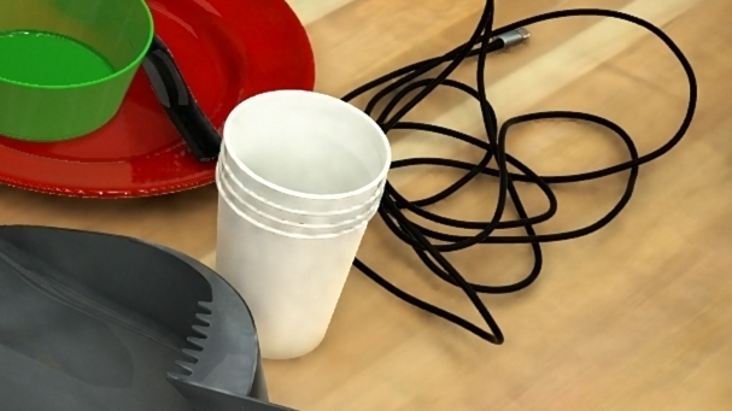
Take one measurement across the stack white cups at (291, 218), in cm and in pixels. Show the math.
Physical size: about 13.0 cm
Endpoints: (264, 357), (317, 94)
Apparent size = sqrt((317 - 264)^2 + (357 - 94)^2) = 268 px
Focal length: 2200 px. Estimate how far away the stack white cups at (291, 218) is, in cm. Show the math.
Depth = focal length * physical size / apparent size = 2200 * 13.0 / 268 = 106.7 cm
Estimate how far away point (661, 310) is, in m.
1.124
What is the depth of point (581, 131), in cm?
123.7
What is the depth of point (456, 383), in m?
1.062
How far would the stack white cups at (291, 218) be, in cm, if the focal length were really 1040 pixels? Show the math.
Depth = focal length * physical size / apparent size = 1040 * 13.0 / 268 = 50.4 cm
